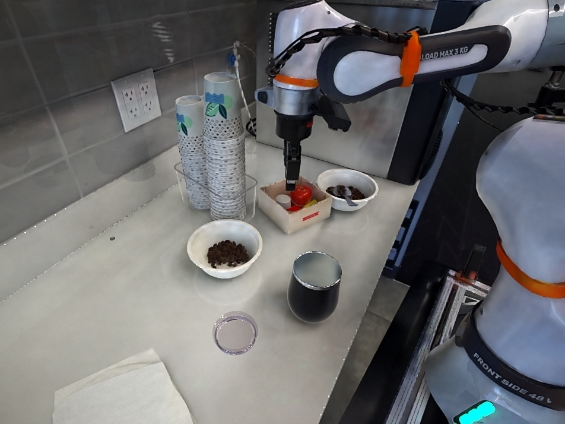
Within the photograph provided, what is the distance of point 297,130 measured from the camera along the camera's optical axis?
2.058 ft

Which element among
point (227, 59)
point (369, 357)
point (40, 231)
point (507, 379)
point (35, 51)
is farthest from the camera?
point (369, 357)

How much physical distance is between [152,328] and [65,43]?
527 millimetres

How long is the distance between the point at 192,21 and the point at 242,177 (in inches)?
16.51

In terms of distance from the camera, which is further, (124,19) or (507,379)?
(124,19)

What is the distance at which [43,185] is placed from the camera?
56.8 cm

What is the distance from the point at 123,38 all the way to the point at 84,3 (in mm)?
91

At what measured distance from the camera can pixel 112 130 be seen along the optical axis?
666 mm

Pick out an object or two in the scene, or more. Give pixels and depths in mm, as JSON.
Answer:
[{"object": "black tumbler", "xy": [315, 302], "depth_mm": 519}]

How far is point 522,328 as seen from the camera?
356 mm

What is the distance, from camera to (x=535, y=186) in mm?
300

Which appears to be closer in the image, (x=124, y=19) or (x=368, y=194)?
(x=124, y=19)

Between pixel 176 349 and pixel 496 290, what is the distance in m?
0.458

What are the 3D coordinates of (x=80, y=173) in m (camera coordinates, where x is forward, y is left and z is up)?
(0.629, 0.425, 0.082)

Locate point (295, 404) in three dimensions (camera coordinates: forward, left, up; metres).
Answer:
(0.468, -0.016, -0.280)

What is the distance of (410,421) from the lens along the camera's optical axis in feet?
1.539

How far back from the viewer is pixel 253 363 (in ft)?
1.671

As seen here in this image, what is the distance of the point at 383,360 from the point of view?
0.579 m
